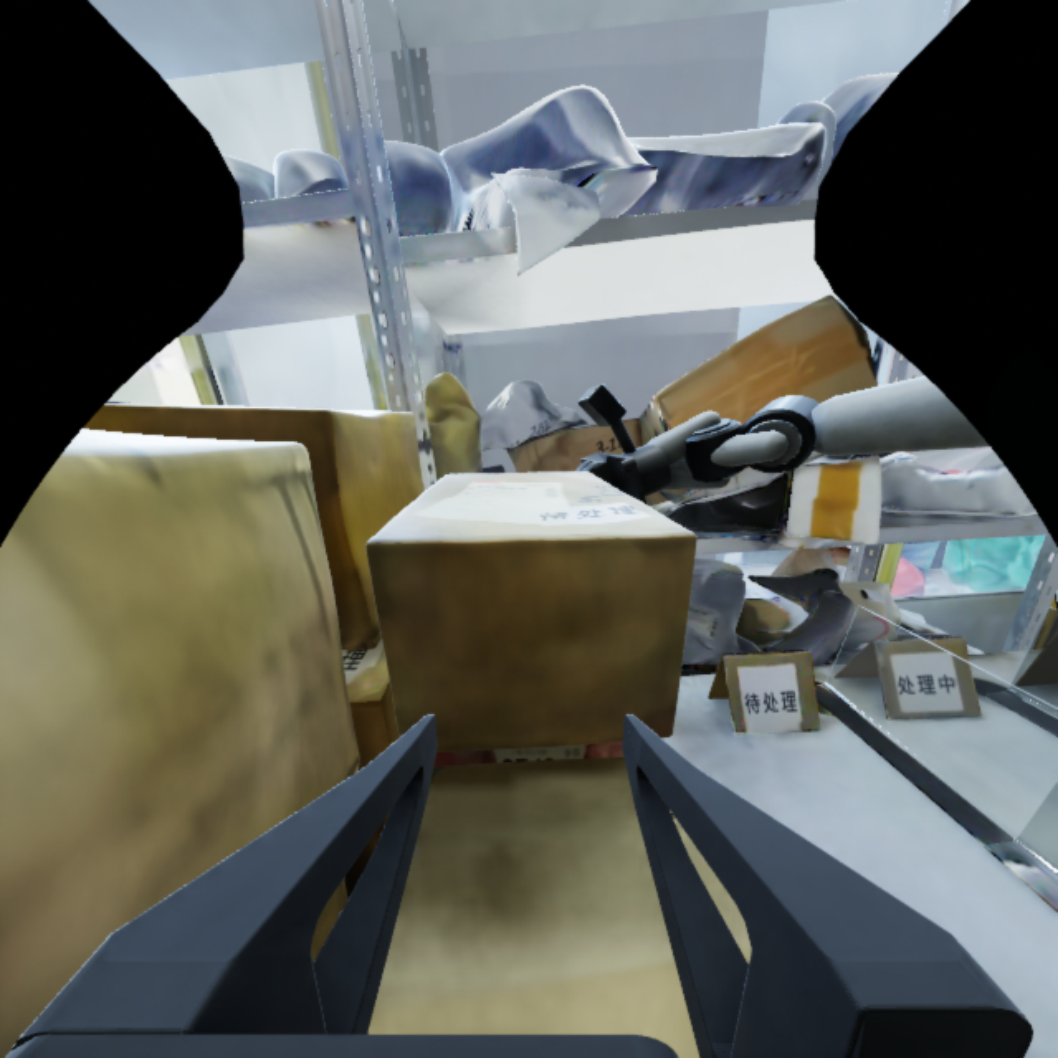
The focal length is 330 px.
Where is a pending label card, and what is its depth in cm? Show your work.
Location: (762, 691)
Edge pixels: (761, 651), (764, 733)
Size in the image = sqrt((764 - 761)^2 + (733 - 651)^2) = 82 px
True size ≈ 9.8 cm
Distance from the camera = focal length * true size / size in the image = 330 * 9.8 / 82 = 39.4 cm
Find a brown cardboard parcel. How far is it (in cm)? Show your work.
Location: (468, 607)
Edge pixels: (377, 615), (689, 603)
Size in the image = sqrt((689 - 377)^2 + (615 - 603)^2) = 312 px
True size ≈ 13.7 cm
Distance from the camera = focal length * true size / size in the image = 330 * 13.7 / 312 = 14.5 cm
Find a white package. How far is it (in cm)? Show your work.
Location: (853, 509)
Edge pixels: (829, 462), (829, 538)
Size in the image = 538 - 462 = 76 px
True size ≈ 10.5 cm
Distance from the camera = focal length * true size / size in the image = 330 * 10.5 / 76 = 45.6 cm
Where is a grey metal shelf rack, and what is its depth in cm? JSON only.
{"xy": [726, 252], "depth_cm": 45.5}
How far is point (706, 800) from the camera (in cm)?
6.7
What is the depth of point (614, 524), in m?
0.155
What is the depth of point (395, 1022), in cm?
9.9
